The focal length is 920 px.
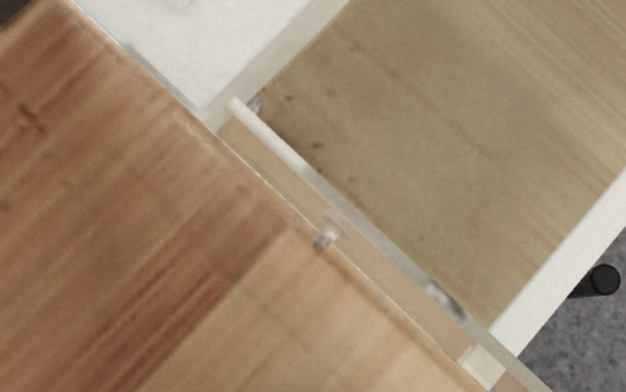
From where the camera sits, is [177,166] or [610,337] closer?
[177,166]

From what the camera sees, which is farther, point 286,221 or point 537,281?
point 537,281

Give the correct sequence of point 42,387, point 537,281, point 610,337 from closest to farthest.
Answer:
point 42,387
point 537,281
point 610,337

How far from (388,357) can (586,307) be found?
67.0 cm

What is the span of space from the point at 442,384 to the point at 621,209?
0.519 feet

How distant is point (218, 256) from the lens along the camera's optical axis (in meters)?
0.169

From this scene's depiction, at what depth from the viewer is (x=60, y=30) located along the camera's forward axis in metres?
0.171

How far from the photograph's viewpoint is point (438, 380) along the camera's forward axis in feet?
0.559

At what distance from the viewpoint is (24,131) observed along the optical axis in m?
0.168

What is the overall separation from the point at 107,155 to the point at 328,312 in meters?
0.050

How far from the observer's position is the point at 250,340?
16.7cm

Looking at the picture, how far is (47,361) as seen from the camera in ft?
0.533

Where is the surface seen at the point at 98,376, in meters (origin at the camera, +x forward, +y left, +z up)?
(0.163, 0.038, -0.032)

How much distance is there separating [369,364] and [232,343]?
0.025 m

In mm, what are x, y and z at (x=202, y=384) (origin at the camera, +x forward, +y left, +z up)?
(165, 20, -34)

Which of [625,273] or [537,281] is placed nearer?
[537,281]

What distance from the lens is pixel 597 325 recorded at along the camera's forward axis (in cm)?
79.7

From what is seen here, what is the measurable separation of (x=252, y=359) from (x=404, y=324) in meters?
0.029

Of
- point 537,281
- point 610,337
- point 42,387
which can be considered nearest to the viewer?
point 42,387

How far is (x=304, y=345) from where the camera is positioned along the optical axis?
0.552ft

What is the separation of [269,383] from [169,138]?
0.048m

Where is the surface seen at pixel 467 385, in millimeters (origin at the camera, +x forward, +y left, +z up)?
(171, -28, -35)

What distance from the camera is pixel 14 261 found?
0.164 m
